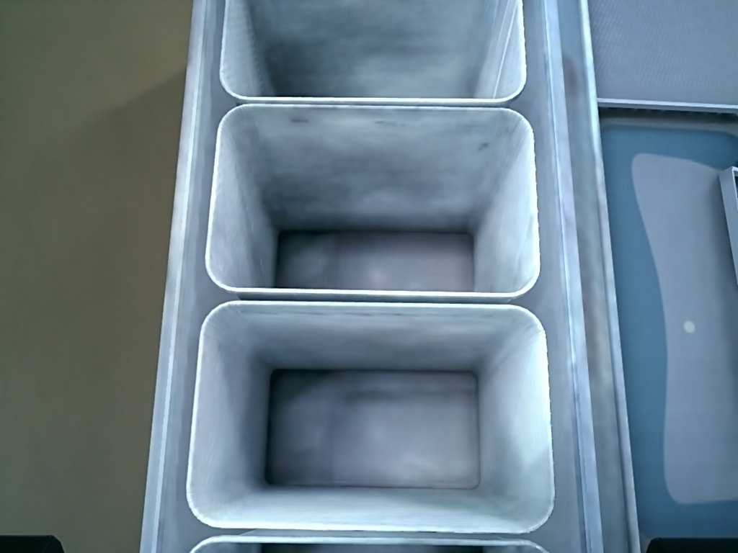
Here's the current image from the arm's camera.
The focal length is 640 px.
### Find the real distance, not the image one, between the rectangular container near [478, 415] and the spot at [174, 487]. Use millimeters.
Straight line: 127 millimeters.

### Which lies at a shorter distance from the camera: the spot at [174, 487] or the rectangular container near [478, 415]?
Looks like the spot at [174, 487].

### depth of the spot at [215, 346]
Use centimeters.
17.7 centimeters.

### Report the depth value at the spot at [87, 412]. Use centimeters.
Maybe 25.7 centimeters.

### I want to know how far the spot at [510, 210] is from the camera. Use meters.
It's 0.201 meters away.

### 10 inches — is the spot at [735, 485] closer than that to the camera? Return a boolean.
true

